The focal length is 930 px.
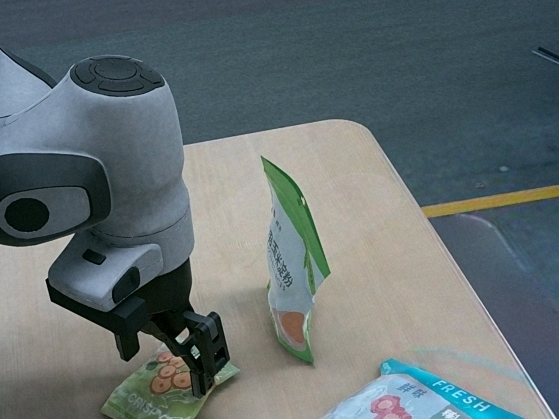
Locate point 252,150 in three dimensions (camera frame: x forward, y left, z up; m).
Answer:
(1.283, 0.037, 0.082)

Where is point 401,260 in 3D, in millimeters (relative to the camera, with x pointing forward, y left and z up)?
(1085, -142, -60)

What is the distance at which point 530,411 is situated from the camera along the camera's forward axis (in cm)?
90.0

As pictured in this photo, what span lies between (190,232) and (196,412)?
0.668ft

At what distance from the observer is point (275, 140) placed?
51.18 inches

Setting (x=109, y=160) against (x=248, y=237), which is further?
(x=248, y=237)

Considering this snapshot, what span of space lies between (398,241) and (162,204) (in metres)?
0.434

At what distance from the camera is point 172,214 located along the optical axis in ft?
2.499

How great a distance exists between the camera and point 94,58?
2.375 ft

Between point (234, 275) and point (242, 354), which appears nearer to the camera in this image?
point (242, 354)

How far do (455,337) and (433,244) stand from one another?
0.508 ft

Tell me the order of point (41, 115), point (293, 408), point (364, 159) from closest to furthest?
point (41, 115)
point (293, 408)
point (364, 159)

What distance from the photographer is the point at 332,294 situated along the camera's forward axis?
3.427 ft

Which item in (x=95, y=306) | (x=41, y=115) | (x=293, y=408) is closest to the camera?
(x=41, y=115)

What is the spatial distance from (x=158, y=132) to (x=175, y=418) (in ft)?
1.031

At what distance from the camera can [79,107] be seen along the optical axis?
688 mm

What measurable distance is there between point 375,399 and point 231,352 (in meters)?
0.186

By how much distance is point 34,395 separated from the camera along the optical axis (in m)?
0.945

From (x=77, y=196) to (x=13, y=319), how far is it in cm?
38.7

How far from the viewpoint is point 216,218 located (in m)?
1.165

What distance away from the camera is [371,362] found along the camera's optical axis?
37.80 inches

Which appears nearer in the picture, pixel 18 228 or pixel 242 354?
pixel 18 228

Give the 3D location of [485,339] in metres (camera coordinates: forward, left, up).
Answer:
(0.979, -0.217, -0.137)
